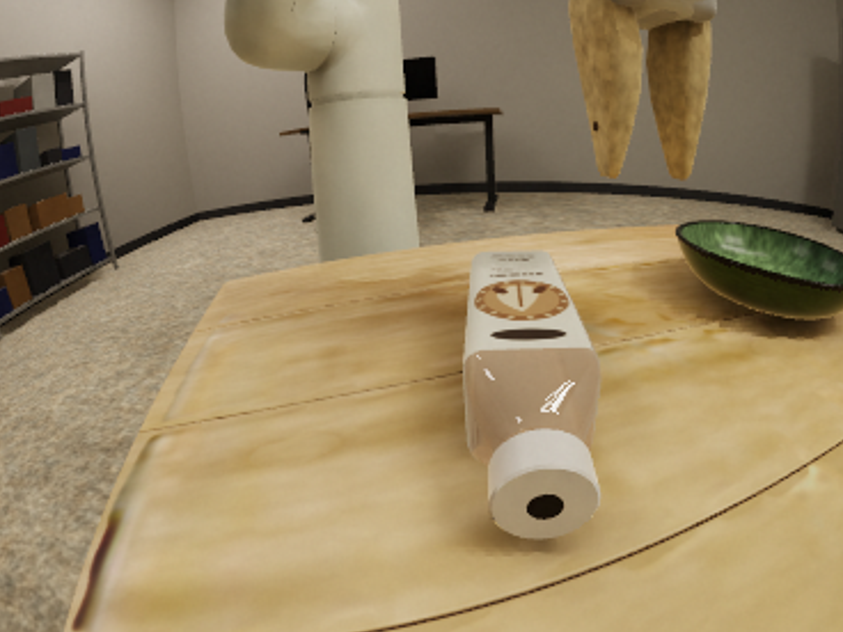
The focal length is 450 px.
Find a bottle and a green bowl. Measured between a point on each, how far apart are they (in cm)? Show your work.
Bottle: pixel (537, 344), depth ~ 17.7 cm
Green bowl: pixel (809, 291), depth ~ 26.3 cm
Offset in the image plane ~ 23.1 cm
Depth offset = 26.3 - 17.7 = 8.6 cm
Total distance = sqrt(offset in the image plane**2 + depth offset**2) = sqrt(23.1**2 + 8.6**2) = 24.6 cm
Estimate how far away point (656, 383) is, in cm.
24.8
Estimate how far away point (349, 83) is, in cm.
53.6
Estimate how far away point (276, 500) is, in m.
0.18
